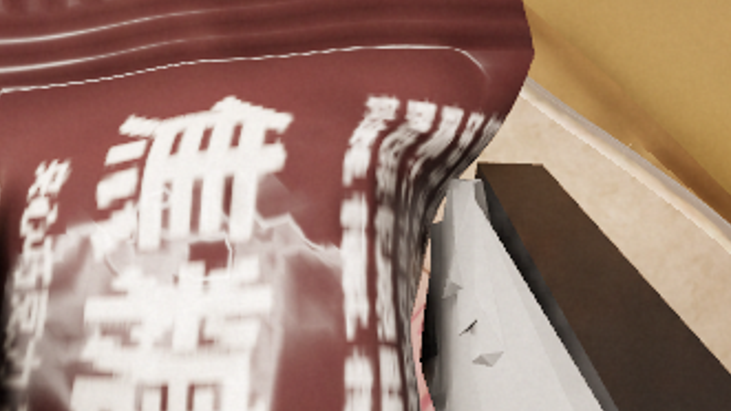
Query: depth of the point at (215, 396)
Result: It's roughly 6.0 cm from the lens.
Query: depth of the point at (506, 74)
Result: It's roughly 7.2 cm from the lens.
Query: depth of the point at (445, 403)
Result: It's roughly 6.6 cm from the lens.
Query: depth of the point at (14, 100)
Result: It's roughly 8.0 cm from the lens.
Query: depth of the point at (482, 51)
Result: It's roughly 7.2 cm from the lens.
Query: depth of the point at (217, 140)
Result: It's roughly 6.7 cm from the lens.
